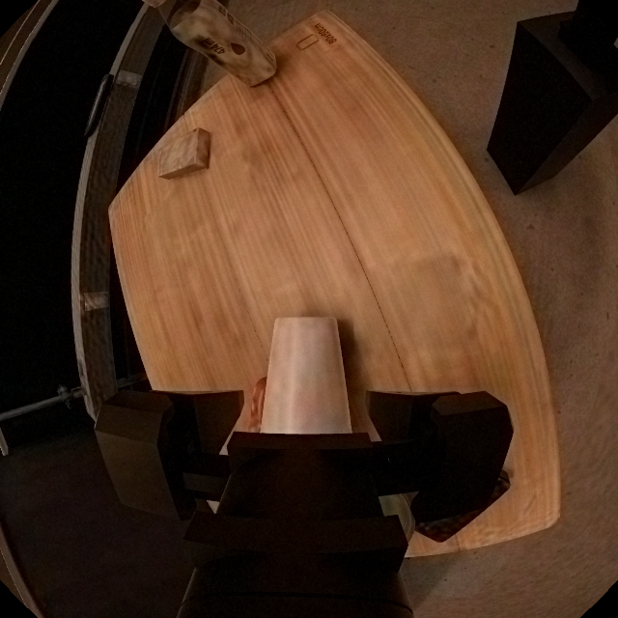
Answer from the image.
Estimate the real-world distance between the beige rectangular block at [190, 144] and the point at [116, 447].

The distance is about 40.0 centimetres.

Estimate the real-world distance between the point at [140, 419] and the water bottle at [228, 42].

The distance is about 37.6 centimetres.

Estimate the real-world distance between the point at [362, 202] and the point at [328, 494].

The distance is about 26.8 centimetres.

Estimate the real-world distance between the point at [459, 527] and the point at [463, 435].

The distance is about 28.1 centimetres.

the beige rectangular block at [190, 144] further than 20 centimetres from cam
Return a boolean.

true

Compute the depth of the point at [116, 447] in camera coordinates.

It's about 8.9 centimetres away.

